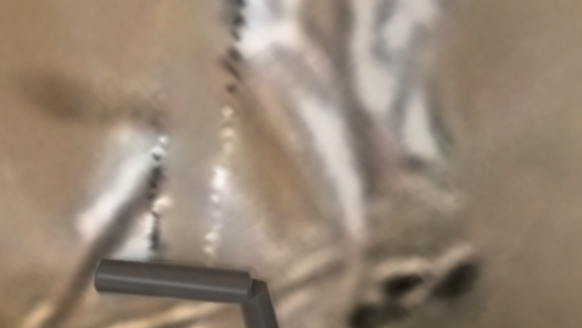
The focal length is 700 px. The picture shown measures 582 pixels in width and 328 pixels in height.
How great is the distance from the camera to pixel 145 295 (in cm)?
9.4

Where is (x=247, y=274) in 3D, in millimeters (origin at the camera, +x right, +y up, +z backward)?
(-6, -15, -94)

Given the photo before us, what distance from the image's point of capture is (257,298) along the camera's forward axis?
0.306 ft

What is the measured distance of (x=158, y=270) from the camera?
9.3 cm

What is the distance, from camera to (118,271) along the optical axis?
92 mm

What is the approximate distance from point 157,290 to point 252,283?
0.041ft

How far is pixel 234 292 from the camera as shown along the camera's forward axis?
0.093 meters

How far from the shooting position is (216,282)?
93 mm

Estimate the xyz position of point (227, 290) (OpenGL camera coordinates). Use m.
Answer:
(-0.008, -0.017, -0.093)

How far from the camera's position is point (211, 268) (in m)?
0.094

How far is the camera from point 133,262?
3.70 inches

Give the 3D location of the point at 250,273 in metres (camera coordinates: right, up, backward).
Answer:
(-0.005, -0.015, -0.094)

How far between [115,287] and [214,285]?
13mm

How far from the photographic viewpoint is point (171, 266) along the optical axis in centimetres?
9.4
